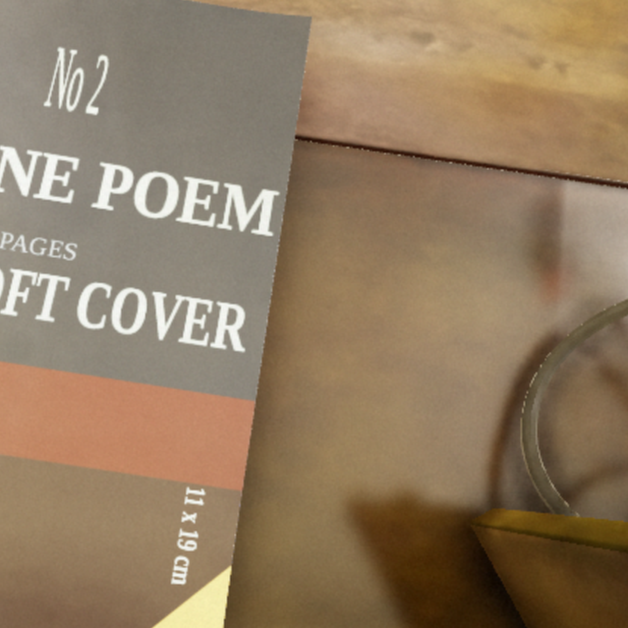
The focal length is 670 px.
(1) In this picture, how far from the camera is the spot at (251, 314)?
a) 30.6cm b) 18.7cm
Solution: b
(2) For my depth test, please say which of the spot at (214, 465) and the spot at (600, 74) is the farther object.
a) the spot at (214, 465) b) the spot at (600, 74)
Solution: b
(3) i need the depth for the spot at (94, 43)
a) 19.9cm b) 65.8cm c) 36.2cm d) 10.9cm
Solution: a
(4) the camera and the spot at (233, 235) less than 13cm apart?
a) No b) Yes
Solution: a
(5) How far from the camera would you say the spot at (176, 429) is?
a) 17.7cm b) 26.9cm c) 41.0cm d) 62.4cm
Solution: a
